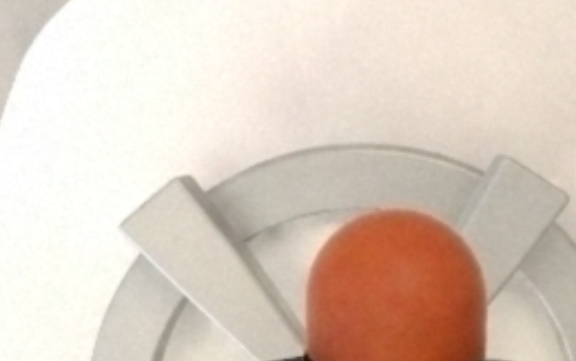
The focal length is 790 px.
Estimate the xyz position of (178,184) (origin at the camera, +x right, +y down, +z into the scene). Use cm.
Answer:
(-2.2, 0.1, 16.9)

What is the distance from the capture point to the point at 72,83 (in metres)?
0.20

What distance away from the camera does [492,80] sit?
0.18 m

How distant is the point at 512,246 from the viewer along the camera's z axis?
162 millimetres

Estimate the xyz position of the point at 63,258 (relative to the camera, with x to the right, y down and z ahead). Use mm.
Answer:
(-53, 19, 198)

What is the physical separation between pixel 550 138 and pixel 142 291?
10.2 centimetres

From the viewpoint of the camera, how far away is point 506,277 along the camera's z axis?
16.3 centimetres

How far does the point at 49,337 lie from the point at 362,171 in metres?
0.09

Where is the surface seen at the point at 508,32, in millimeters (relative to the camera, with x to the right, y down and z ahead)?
(52, -35, 182)

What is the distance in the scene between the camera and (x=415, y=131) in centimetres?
18.6

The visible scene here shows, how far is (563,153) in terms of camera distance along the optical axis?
0.598 ft

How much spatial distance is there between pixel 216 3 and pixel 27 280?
0.262ft

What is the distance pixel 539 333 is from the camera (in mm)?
184

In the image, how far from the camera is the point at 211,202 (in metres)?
0.18

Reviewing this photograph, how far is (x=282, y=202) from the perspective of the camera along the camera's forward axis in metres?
0.18
